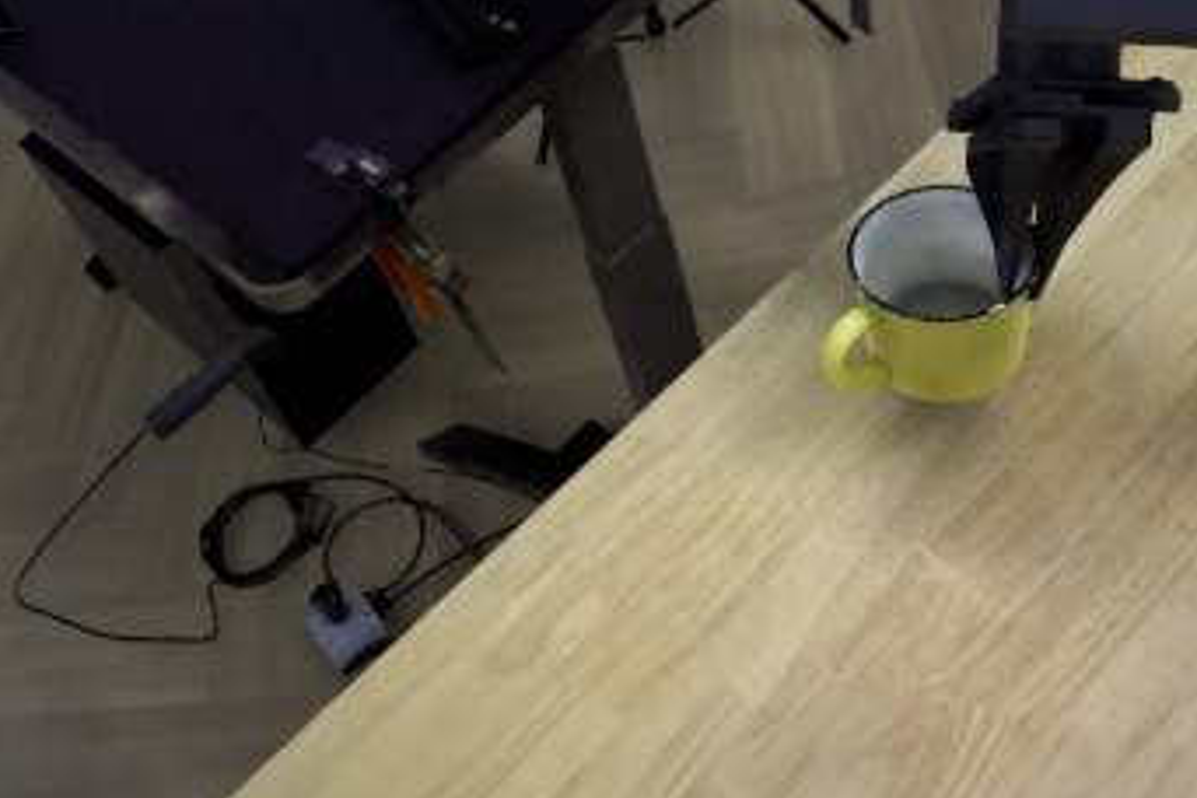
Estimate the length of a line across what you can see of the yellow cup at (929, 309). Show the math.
Physical span ≈ 11.7 cm
Endpoints: (914, 395), (953, 186)
Span in the image = √((953 − 914)² + (395 − 186)²) = 213 px
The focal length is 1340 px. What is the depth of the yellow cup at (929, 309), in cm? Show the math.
Depth = focal length × physical span ÷ span in the image = 1340 × 11.7 ÷ 213 = 73.6 cm
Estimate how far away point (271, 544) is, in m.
1.75
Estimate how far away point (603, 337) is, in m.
1.82
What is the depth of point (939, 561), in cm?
73.4
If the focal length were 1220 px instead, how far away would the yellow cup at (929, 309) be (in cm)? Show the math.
Depth = focal length × physical span ÷ span in the image = 1220 × 11.7 ÷ 213 = 67.0 cm
